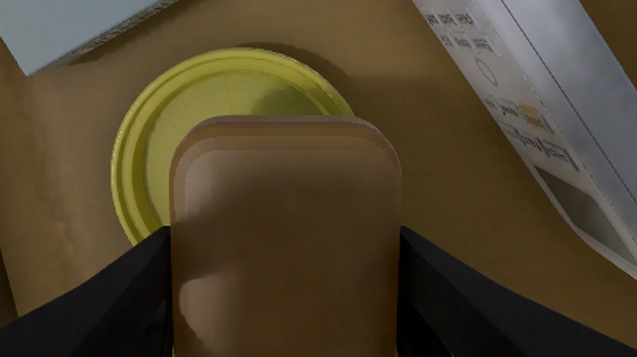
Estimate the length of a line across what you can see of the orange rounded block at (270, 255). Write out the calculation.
True span: about 4.1 cm
Edges: (170, 255), (399, 255)
Span in the image = 399 - 170 = 229 px
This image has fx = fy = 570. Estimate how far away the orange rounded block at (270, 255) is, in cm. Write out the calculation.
Depth = focal length * true span / span in the image = 570 * 4.1 / 229 = 10.2 cm
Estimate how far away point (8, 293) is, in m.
0.143
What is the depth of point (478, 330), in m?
0.069
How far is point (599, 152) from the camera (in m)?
0.097
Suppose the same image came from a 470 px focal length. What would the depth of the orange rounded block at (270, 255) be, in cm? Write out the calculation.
Depth = focal length * true span / span in the image = 470 * 4.1 / 229 = 8.4 cm
